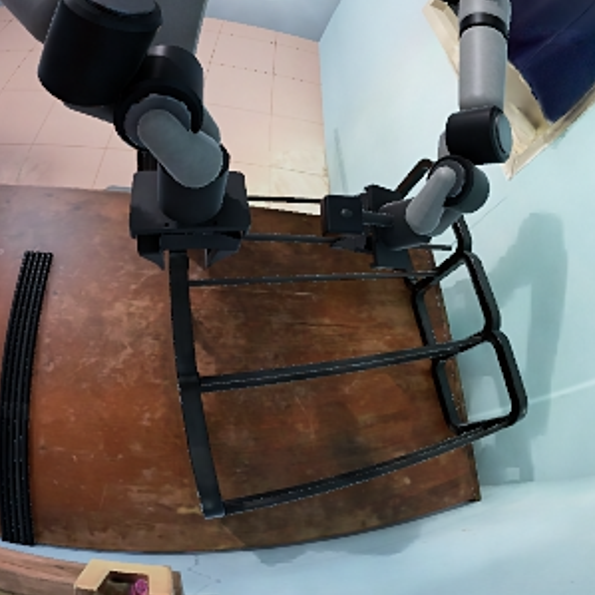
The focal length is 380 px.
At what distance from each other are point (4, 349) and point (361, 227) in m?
0.564

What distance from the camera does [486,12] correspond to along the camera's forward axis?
1.082 feet

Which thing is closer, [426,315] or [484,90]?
[484,90]

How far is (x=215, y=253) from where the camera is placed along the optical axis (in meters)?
0.340

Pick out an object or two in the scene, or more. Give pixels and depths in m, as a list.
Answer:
- black rod (289, 369): 0.460 m

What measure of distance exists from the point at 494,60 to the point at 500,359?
1.419 feet

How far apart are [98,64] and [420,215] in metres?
0.329

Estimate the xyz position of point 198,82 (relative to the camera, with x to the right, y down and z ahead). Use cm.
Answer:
(-6.7, -13.0, 20.8)

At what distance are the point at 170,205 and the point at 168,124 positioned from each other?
91mm

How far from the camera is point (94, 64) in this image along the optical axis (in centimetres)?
15.6

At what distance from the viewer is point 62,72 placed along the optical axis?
15.4cm

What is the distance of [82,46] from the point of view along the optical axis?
0.145 metres

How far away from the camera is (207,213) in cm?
29.7

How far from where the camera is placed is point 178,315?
40.9 centimetres

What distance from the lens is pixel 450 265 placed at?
0.632 meters

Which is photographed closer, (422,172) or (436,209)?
(436,209)

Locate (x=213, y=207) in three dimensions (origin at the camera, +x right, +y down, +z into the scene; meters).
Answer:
(-0.068, -0.070, 0.297)

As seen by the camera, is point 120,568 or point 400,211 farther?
point 400,211
